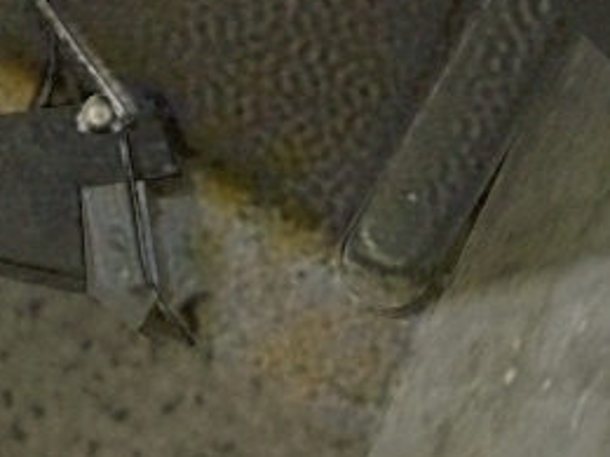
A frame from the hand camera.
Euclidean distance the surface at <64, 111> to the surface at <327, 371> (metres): 0.28
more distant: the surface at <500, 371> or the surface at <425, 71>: surface at <425, 71>
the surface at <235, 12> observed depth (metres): 1.34
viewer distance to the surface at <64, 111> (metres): 1.25
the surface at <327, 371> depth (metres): 1.31
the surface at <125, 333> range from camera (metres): 1.28
